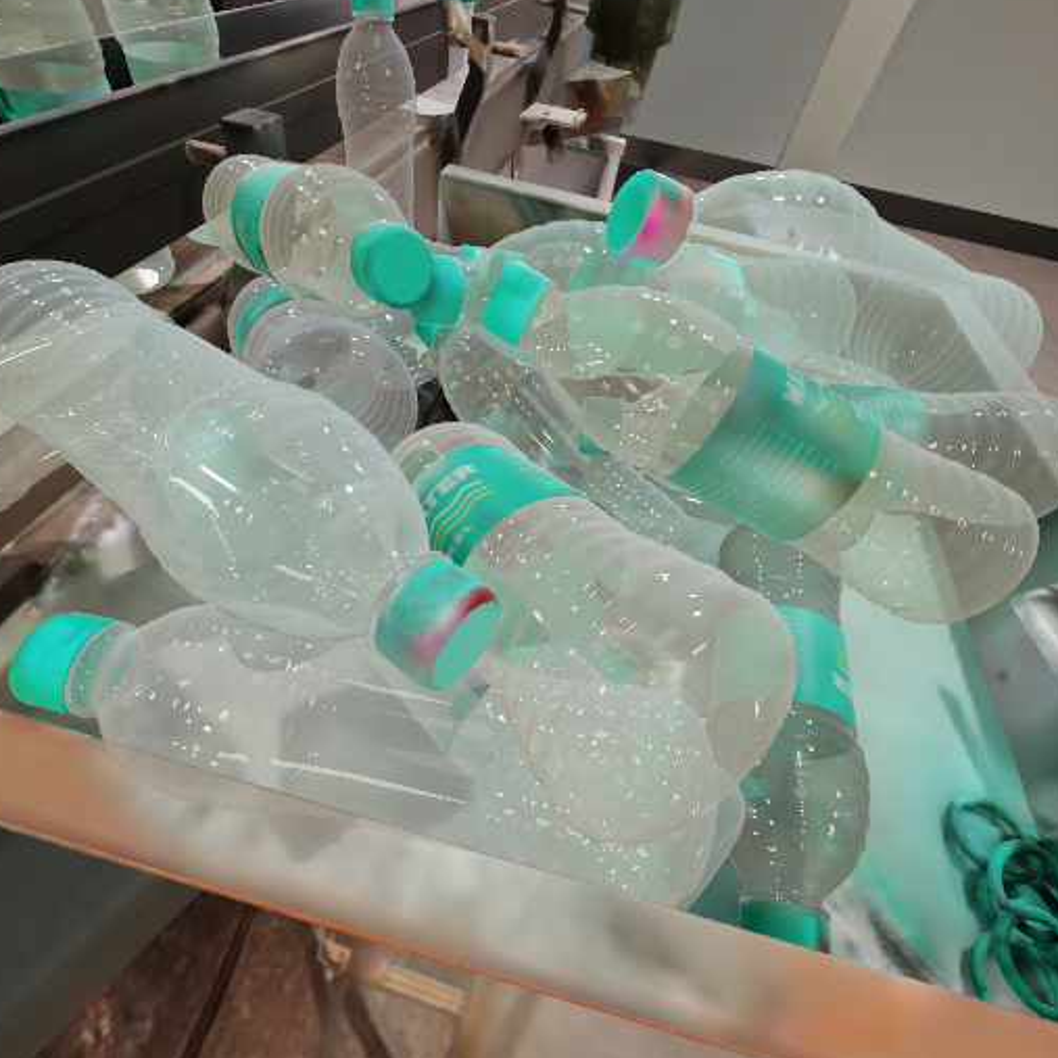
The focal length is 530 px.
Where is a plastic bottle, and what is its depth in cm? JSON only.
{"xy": [211, 493], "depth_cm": 13.2}
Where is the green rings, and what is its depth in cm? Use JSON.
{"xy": [1002, 942], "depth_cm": 22.2}
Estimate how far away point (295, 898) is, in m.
0.14
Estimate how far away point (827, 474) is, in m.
0.20
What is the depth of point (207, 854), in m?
0.14
